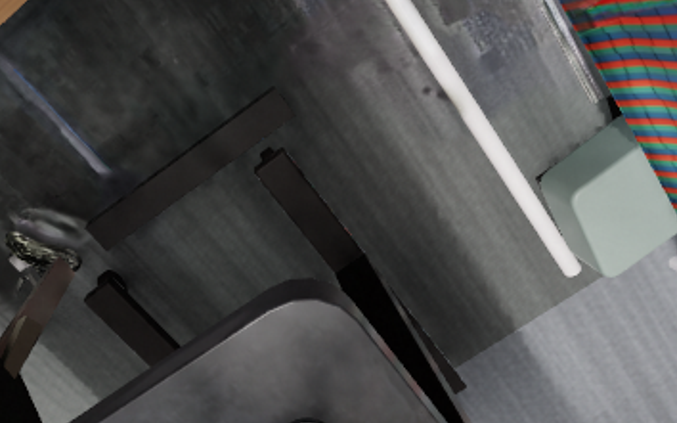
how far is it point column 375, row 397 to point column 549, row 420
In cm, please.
Best guess: 137.7 centimeters.
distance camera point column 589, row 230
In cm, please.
It's about 106.0 centimeters away.
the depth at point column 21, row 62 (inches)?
Point column 21, row 62 sits about 33.7 inches away.
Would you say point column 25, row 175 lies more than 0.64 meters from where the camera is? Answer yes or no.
Yes
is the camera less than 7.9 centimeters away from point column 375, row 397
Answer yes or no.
No
